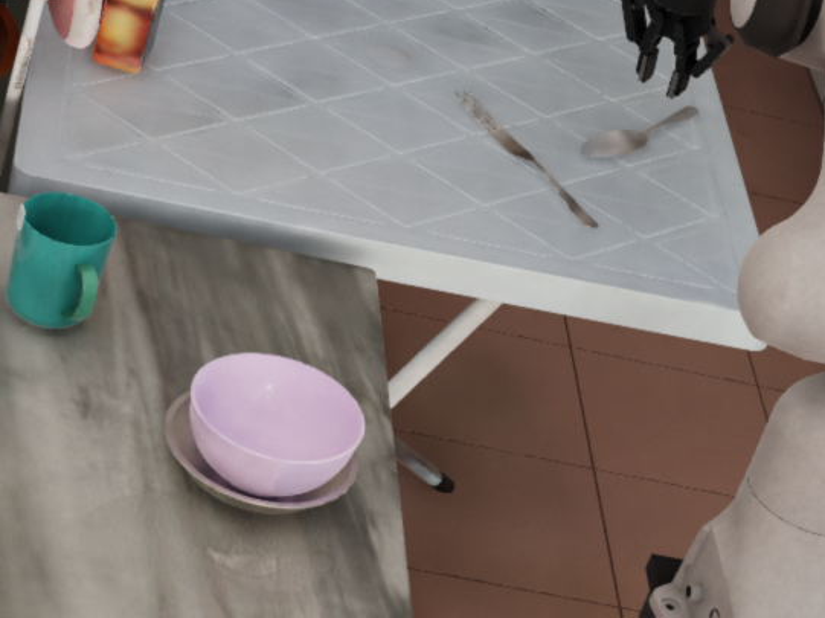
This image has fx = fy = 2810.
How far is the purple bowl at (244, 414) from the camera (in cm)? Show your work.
True span ≈ 15.0 cm
Edge pixels: (191, 424), (364, 424)
Span in pixels = 364 − 191 = 173 px
Depth = focal length × true span / span in pixels = 2810 × 15.0 / 173 = 243.6 cm
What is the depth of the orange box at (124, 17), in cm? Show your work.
True span ≈ 6.2 cm
Edge pixels: (102, 12), (158, 25)
Span in pixels = √((158 − 102)² + (25 − 12)²) = 57 px
Depth = focal length × true span / span in pixels = 2810 × 6.2 / 57 = 305.6 cm
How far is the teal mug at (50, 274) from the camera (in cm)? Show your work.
True span ≈ 12.1 cm
Edge pixels: (35, 324), (75, 195)
Span in pixels = √((75 − 35)² + (324 − 195)²) = 135 px
Depth = focal length × true span / span in pixels = 2810 × 12.1 / 135 = 251.9 cm
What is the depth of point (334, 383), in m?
2.42
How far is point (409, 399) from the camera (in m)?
3.94
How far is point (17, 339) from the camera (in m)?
2.46
